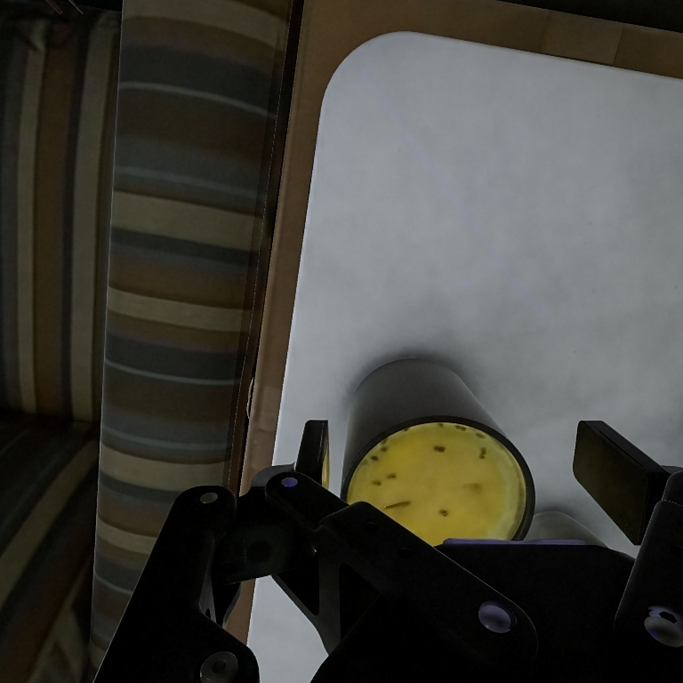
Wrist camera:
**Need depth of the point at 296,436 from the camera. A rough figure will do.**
31 centimeters

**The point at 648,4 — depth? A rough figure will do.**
32 centimeters

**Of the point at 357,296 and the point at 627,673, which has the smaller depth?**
the point at 627,673

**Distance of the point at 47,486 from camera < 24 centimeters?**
no

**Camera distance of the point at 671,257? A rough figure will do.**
27 centimeters

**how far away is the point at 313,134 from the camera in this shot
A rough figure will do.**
30 centimeters

